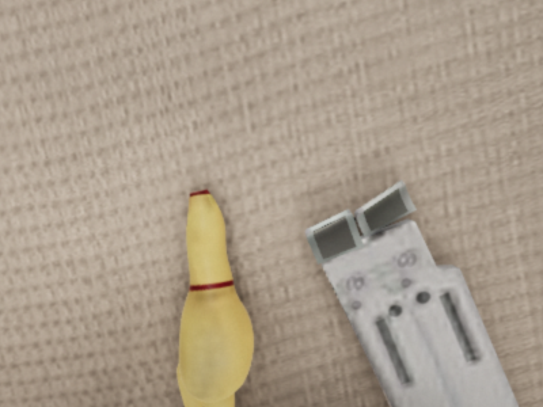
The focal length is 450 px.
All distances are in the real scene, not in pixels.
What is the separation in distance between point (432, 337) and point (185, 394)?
13.7 cm

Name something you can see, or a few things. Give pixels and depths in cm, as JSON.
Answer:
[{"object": "silver laptop stand", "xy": [456, 369], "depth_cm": 24.7}, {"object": "yellow rubber chicken", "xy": [211, 289], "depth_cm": 22.5}]

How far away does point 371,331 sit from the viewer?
243mm

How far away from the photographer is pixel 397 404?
249 mm

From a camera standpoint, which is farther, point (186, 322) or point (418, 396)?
point (418, 396)

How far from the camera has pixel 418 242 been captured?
0.238 metres

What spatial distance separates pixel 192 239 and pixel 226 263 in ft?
0.073

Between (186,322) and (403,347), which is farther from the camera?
(403,347)

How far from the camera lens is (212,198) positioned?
0.761 feet

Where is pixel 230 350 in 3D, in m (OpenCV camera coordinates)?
(-0.021, 0.074, 0.219)

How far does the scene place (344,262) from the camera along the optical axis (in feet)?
0.780

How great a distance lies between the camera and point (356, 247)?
0.235m

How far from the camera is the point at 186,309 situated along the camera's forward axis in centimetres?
22.8

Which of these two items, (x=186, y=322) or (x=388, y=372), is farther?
(x=388, y=372)

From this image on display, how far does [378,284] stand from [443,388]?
0.228 ft

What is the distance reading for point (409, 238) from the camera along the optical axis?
0.778ft

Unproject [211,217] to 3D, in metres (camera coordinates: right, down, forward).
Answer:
(-0.031, 0.008, 0.227)

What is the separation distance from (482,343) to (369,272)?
72 millimetres
